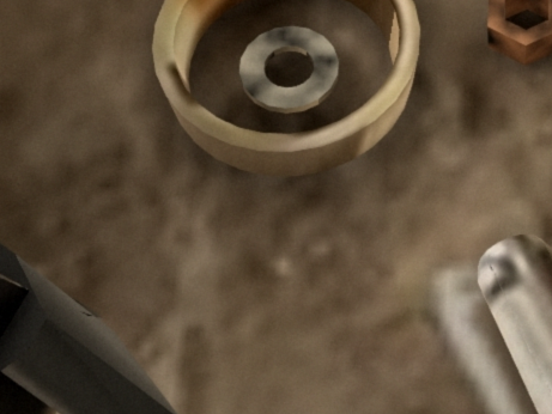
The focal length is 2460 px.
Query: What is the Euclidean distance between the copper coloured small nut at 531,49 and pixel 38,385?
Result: Approximately 0.277 m.
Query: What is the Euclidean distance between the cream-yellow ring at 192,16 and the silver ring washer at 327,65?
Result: Approximately 0.025 m.
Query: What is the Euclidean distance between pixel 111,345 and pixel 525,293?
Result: Approximately 0.232 m.
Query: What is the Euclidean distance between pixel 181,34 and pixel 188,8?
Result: Approximately 0.005 m.
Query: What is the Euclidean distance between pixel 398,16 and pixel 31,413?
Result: Approximately 0.265 m.
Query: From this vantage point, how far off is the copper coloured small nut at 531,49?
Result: Approximately 0.413 m.
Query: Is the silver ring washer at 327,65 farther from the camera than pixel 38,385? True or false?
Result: True.
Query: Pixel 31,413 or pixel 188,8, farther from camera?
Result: Pixel 188,8.
